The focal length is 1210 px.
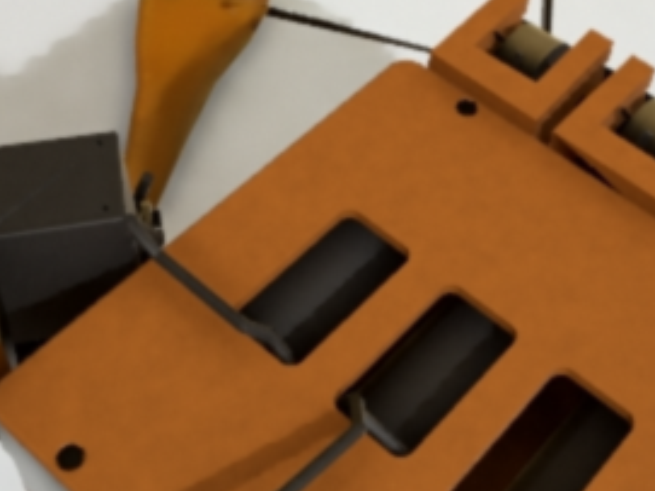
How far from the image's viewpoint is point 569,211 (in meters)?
0.259

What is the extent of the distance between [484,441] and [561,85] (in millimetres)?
89

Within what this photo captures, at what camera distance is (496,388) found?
23.5cm

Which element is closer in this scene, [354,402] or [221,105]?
[354,402]

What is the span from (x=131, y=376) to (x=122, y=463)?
0.69 inches

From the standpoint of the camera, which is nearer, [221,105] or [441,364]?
[441,364]

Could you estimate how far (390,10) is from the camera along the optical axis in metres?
0.553

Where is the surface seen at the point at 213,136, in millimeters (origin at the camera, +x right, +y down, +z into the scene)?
(-47, -45, 498)

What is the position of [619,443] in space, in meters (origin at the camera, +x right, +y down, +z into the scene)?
(0.056, 0.038, 0.235)

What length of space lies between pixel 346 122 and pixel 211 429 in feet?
0.260

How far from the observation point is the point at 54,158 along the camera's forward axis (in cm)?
25.3

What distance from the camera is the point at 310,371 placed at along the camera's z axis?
237 mm

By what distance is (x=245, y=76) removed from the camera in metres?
0.517

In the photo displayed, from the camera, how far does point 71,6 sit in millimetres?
518

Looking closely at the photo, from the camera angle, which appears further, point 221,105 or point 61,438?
point 221,105

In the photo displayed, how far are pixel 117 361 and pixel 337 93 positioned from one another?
30.1 cm

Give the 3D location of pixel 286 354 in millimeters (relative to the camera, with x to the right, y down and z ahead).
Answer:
(-8, 21, 241)

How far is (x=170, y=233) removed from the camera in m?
0.471

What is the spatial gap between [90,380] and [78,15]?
313 millimetres

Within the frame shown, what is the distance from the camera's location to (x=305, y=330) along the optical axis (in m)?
0.253

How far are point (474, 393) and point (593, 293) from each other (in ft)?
0.113
